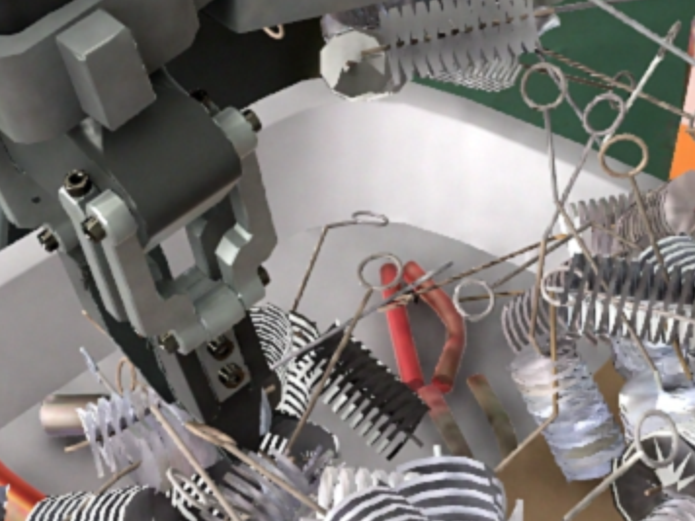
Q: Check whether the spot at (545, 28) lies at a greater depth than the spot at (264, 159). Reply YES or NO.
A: NO
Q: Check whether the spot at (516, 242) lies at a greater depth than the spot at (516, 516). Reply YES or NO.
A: YES
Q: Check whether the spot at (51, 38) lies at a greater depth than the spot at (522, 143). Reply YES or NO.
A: NO
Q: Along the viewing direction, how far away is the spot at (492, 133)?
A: 706 mm
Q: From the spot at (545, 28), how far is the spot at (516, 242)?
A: 147 mm
